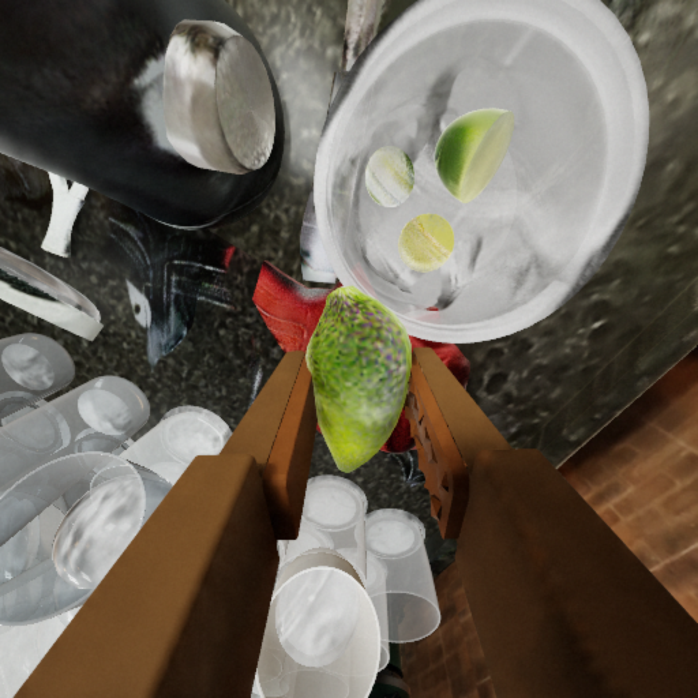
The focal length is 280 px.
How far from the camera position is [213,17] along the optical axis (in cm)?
12.7

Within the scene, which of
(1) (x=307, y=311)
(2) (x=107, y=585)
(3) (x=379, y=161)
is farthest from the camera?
(1) (x=307, y=311)

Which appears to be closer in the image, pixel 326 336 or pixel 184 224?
pixel 326 336

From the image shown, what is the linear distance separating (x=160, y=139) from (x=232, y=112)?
0.034 metres

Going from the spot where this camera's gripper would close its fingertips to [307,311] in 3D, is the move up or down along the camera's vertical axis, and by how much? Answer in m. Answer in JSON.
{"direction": "up", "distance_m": 0.037}

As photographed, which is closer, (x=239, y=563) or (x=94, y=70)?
(x=239, y=563)

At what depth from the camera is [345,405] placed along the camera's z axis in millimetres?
52

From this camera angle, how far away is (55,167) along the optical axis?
116 millimetres

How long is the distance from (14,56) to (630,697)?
155 mm

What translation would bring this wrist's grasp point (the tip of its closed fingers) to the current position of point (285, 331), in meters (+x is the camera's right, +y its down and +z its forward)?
(-0.055, -0.021, 0.166)

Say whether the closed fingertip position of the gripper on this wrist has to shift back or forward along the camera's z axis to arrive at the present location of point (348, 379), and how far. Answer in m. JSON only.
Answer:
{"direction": "back", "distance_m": 0.017}

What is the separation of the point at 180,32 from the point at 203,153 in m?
0.037

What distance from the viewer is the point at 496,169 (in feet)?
0.642

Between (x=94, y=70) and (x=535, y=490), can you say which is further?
(x=94, y=70)

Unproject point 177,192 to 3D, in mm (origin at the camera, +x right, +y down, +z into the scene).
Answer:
(-95, -87, 156)

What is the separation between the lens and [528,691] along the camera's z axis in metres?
0.023

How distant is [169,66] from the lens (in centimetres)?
10.5

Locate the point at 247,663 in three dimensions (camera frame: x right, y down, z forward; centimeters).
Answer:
(-1.0, 3.2, 2.8)

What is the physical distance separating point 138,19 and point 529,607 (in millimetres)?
168

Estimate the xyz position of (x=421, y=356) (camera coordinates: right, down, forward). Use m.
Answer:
(0.016, 0.002, 0.061)

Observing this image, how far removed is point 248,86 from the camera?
0.393ft

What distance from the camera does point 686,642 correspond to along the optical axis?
0.017m

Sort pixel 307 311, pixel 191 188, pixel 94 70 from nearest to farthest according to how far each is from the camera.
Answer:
pixel 94 70, pixel 191 188, pixel 307 311

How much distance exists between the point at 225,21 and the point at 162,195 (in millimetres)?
89

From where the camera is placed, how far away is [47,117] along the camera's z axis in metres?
0.091

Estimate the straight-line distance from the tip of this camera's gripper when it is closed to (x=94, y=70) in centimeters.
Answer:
12.8

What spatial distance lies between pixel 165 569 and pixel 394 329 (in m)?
0.044
